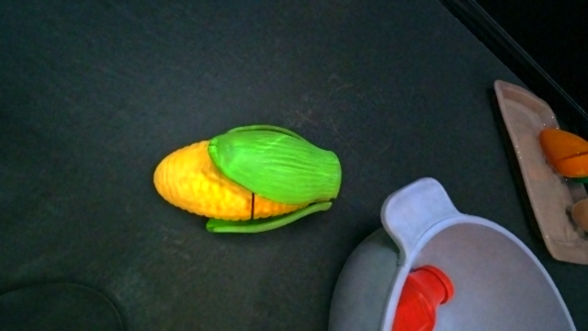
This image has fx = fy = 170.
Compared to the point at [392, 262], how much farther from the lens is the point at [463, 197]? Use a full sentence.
The difference in camera distance, the point at [463, 197] minus the point at [392, 262], is 3.9 inches.

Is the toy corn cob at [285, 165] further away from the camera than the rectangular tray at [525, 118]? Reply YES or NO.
NO

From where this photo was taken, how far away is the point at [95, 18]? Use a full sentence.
The point at [95, 18] has a depth from the camera of 3.8 inches.

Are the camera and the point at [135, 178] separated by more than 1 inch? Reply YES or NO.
YES

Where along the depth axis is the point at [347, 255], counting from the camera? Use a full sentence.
The range from the camera to the point at [347, 255] is 4.4 inches.

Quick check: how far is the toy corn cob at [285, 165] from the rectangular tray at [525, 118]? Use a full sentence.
The distance separating the toy corn cob at [285, 165] and the rectangular tray at [525, 118] is roughly 15.4 inches.

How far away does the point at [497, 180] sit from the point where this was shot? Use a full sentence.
The depth of the point at [497, 180] is 7.5 inches.

